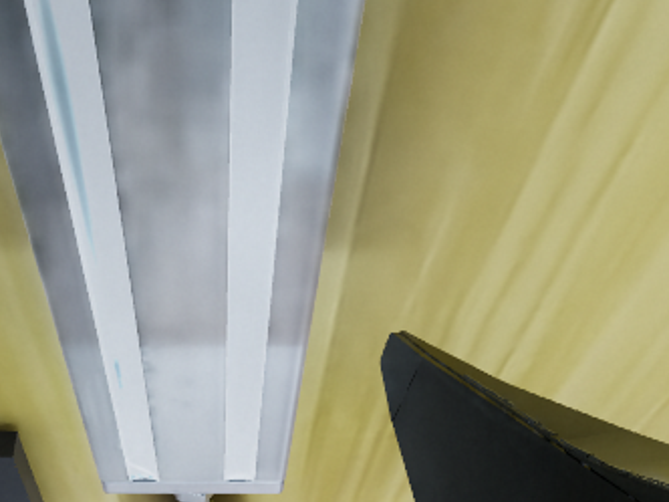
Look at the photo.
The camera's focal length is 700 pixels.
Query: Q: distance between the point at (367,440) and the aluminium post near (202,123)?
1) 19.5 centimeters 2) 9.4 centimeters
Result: 1
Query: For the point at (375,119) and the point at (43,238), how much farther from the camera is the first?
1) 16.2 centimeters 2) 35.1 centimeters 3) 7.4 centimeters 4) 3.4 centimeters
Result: 4
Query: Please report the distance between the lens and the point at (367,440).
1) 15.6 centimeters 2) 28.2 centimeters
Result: 2
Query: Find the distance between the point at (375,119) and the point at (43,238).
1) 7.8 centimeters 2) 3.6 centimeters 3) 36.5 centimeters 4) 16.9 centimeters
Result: 1
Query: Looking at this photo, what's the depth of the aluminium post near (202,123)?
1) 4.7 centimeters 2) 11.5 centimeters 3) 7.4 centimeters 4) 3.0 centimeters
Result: 2
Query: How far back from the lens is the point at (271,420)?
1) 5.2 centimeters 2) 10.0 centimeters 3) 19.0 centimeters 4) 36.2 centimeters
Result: 3
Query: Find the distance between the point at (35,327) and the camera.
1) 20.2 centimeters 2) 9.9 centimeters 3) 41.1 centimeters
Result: 1
